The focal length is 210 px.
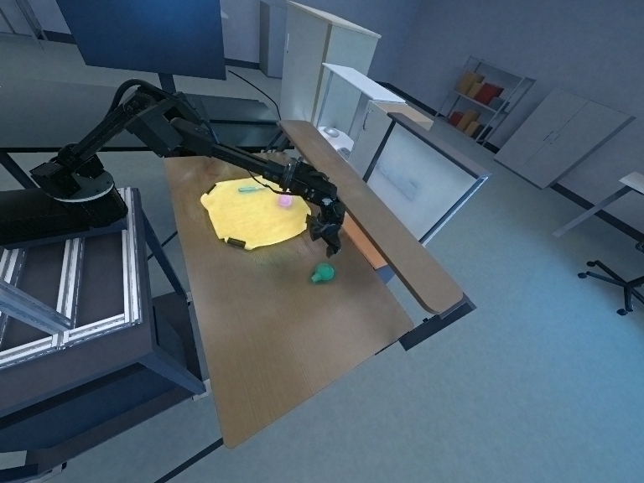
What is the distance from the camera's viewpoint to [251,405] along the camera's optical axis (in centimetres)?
35.7

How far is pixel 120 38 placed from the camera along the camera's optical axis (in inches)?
35.19

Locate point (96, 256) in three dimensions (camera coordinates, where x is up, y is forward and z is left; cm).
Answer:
(-3.1, 45.5, 47.8)

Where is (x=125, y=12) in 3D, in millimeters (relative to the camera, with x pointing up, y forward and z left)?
(912, 855, 785)

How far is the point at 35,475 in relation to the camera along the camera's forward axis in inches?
23.44

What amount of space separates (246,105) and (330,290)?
1268 millimetres

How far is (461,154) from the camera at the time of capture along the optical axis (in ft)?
2.219

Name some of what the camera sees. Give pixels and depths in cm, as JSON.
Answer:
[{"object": "yellow cloth", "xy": [224, 199], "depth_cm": 64.5}]

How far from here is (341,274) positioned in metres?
0.571

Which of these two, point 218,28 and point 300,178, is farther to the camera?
point 218,28

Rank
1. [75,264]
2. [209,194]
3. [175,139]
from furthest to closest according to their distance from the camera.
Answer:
[209,194] → [75,264] → [175,139]

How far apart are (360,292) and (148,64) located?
1374 mm

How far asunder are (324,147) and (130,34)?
989mm

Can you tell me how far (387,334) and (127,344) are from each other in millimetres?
506

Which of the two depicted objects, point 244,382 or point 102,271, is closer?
point 244,382

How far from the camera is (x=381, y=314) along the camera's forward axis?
52.1 cm

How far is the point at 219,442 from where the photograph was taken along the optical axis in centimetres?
55.4

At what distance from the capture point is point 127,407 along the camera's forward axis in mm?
682
